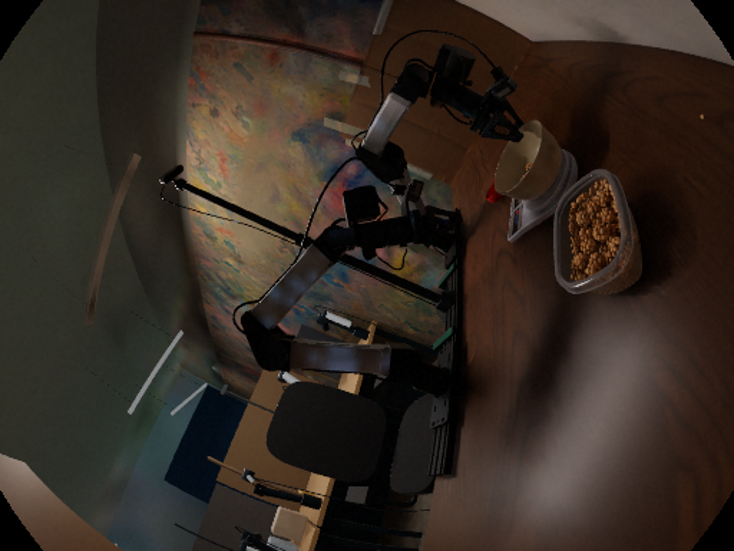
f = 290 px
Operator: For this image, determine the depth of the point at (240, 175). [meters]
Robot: The depth is 1.60 m.
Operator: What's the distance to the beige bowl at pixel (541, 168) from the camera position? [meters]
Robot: Around 0.41 m.
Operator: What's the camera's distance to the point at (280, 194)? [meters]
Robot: Estimated at 1.64 m.
